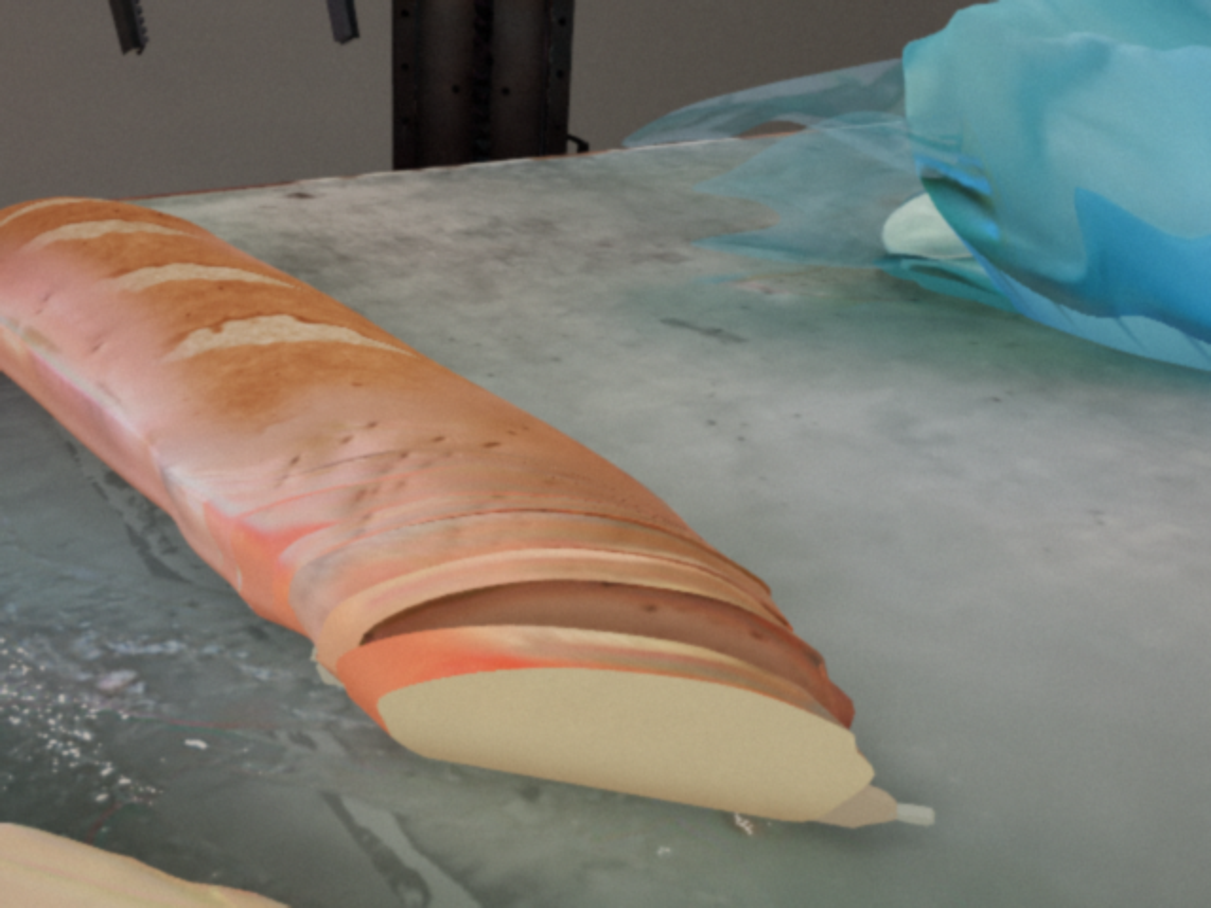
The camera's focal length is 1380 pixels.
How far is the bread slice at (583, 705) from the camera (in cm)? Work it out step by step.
Real size ≈ 13.5 cm
Edges: (336, 661), (862, 755)
Size in pixels = √((862 - 336)² + (755 - 661)²) = 534 px
Distance from the camera = focal length × real size / size in pixels = 1380 × 13.5 / 534 = 34.9 cm
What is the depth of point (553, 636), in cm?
32.8
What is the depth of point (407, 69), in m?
1.062
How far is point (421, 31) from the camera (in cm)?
108.5
